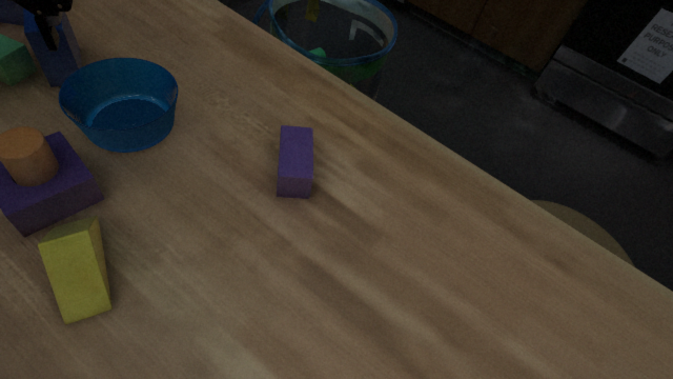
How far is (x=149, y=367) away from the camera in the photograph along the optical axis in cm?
34.0

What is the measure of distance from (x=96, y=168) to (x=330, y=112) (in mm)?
289

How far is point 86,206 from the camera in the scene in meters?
0.41

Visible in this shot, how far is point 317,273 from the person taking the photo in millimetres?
414

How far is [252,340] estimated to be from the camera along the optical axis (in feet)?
1.20

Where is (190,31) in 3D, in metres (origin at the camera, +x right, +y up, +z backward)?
(-0.218, 0.237, -0.616)

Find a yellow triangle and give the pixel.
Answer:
[87, 292]

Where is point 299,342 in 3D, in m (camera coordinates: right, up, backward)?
(-0.034, -0.138, -0.371)

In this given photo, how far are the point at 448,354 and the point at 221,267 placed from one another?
23.2cm

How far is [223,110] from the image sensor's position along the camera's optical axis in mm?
529

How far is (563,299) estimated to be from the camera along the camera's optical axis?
17.34 inches

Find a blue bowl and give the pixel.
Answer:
(126, 108)

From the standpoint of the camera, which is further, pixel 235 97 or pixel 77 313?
pixel 235 97

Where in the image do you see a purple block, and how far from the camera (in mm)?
(302, 146), 461 mm

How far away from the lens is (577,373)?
39.4 cm

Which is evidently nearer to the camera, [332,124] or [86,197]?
[86,197]

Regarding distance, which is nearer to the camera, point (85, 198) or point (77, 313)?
point (77, 313)

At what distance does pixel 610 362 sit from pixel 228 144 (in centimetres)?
46.8

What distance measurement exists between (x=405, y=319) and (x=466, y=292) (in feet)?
0.25

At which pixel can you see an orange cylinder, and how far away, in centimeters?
(24, 165), 35.9 centimeters

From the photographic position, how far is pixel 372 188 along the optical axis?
0.49 metres
